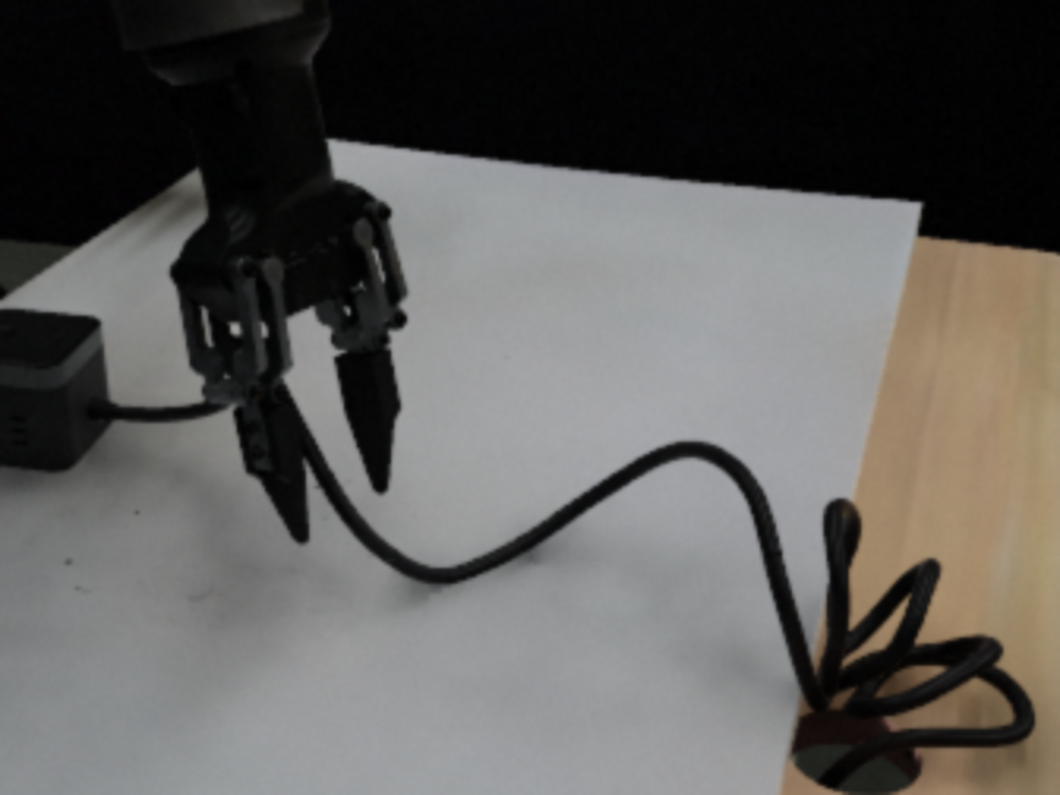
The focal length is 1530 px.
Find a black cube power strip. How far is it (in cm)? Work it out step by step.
Location: (26, 367)
Endpoints: (29, 309), (29, 470)
Span in the image = 470 - 309 = 161 px
True span: about 8.1 cm
Depth = focal length * true span / span in the image = 1530 * 8.1 / 161 = 77.0 cm
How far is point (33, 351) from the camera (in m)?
0.719
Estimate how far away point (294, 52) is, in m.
0.543
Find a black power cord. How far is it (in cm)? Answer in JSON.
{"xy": [607, 490], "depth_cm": 64.9}
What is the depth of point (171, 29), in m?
0.526
